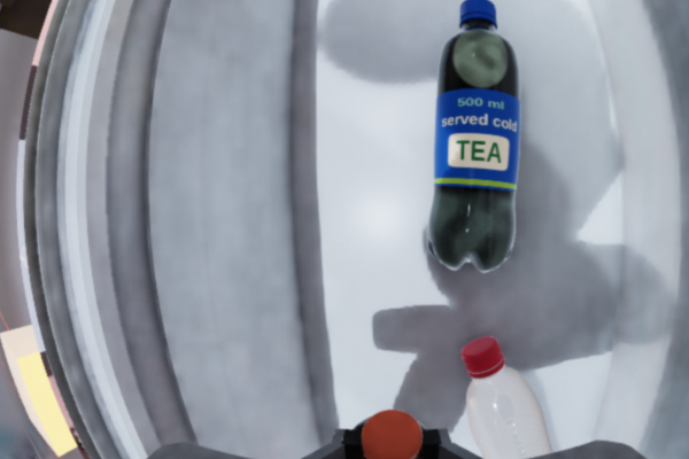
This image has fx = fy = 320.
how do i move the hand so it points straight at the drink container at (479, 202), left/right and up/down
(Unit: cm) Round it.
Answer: Right: 6 cm and up: 13 cm.
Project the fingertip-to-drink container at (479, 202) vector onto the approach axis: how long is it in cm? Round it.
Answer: About 4 cm.
